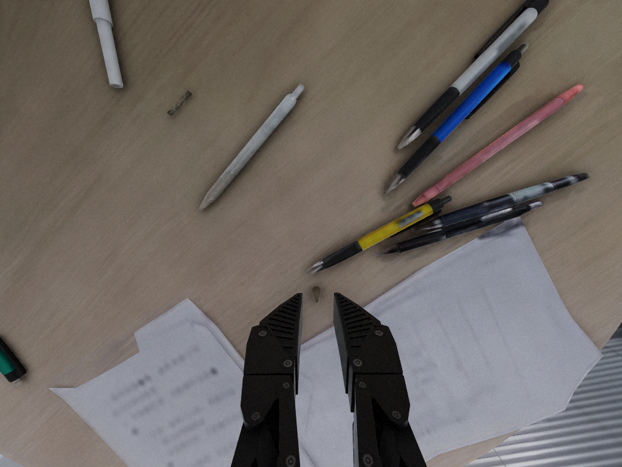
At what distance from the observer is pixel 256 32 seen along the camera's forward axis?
16.7cm

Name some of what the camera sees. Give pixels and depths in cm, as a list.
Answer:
- silver-grey pen (463, 84): 16.6 cm
- white pen barrel (104, 28): 15.9 cm
- pink pen (538, 118): 17.3 cm
- pale grey-white pen (249, 148): 17.8 cm
- black pen (482, 221): 19.2 cm
- blue pen (500, 69): 16.4 cm

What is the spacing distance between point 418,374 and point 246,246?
0.236 m

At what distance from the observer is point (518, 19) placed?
0.519 feet

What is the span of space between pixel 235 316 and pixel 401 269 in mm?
177

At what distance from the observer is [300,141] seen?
0.186 meters

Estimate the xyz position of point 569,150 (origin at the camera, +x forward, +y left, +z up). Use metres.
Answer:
(0.187, -0.226, 0.073)

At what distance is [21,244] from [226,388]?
0.816ft

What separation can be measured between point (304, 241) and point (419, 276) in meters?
0.120

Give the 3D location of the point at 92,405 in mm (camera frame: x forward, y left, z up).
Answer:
(251, 256, -201)

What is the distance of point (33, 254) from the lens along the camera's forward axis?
20.9 cm

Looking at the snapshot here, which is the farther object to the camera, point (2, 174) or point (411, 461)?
point (2, 174)

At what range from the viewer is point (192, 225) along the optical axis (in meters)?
0.203

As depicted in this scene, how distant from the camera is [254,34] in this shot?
16.8 cm

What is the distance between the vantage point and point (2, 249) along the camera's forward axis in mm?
208

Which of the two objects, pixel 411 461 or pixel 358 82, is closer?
pixel 411 461

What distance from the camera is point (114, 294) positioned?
0.219 meters

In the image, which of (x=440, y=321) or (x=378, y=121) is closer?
(x=378, y=121)
